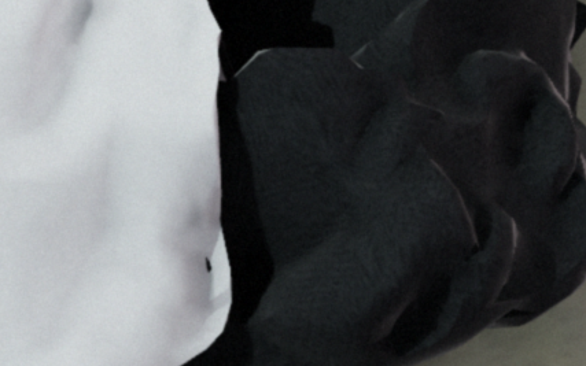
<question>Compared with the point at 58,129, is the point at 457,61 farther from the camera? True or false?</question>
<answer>true</answer>
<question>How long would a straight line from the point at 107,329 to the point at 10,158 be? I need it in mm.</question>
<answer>47</answer>
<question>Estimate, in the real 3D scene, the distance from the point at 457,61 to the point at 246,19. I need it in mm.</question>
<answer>78</answer>
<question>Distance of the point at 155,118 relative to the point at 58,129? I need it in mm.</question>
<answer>23</answer>
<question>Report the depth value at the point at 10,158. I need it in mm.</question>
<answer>232</answer>
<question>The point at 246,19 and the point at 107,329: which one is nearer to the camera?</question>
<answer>point at 107,329</answer>
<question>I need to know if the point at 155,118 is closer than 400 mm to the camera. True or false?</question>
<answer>true</answer>
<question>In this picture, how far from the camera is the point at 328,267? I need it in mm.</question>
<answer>238</answer>
